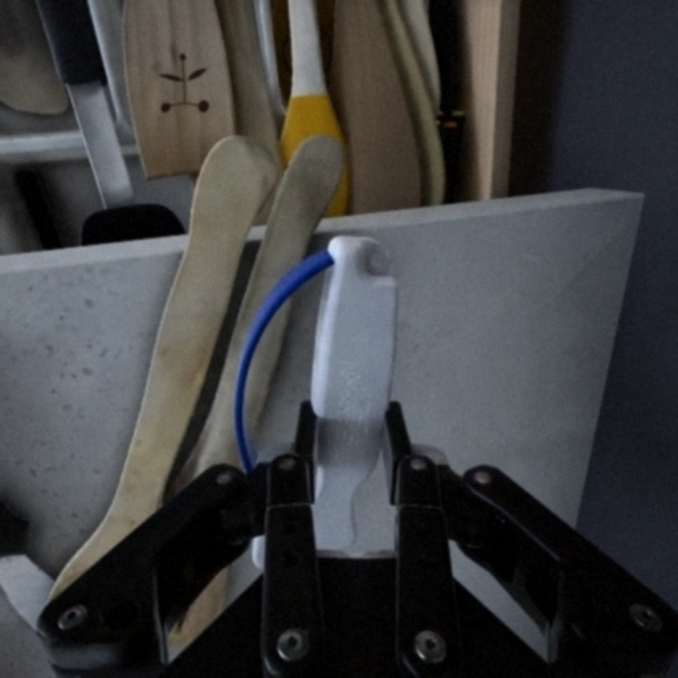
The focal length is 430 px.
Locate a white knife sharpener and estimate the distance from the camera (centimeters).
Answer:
(343, 424), 16.6 centimeters

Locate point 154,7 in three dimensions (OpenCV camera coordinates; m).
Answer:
(-0.102, -0.184, 0.240)

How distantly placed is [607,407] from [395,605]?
0.223 metres

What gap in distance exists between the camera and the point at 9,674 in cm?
26.4

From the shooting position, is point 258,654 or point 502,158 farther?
point 502,158

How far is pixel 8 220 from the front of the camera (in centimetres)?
28.2

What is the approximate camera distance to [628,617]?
0.090 meters

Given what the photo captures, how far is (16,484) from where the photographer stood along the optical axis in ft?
0.705

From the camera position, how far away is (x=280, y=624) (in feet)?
0.276

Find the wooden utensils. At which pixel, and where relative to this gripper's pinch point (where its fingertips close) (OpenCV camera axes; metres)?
(192, 294), offset (-0.067, -0.053, 0.005)

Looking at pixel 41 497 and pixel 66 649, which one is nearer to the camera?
pixel 66 649

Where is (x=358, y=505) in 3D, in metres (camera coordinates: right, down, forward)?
(0.012, 0.100, 0.261)

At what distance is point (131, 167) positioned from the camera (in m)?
0.304

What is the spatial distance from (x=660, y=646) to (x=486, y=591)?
26.6cm

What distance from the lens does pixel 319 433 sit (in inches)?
6.57

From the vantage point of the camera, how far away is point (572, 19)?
0.246 meters

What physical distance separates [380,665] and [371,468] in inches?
3.72

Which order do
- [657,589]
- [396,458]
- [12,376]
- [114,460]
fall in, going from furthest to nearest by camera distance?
[657,589] > [114,460] > [12,376] > [396,458]

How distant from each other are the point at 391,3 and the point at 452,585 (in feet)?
0.971
